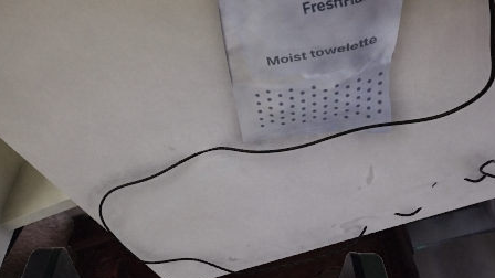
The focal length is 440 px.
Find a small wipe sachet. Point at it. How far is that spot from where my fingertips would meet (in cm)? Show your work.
Where the fingertips would meet: at (210, 250), depth ~ 11.1 cm
Small wipe sachet: at (281, 13), depth ~ 14.3 cm
Ahead = object depth - fingertip depth = 14.3 - 11.1 = 3.2 cm
Right of the fingertips ~ 2.2 cm
Down from the fingertips ~ -7.1 cm
Total distance = sqrt(ahead**2 + right**2 + down**2) = sqrt(3.2**2 + 2.2**2 + (-7.1)**2) = 8.1 cm
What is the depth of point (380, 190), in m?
0.213
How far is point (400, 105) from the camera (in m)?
0.177
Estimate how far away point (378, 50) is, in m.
0.155
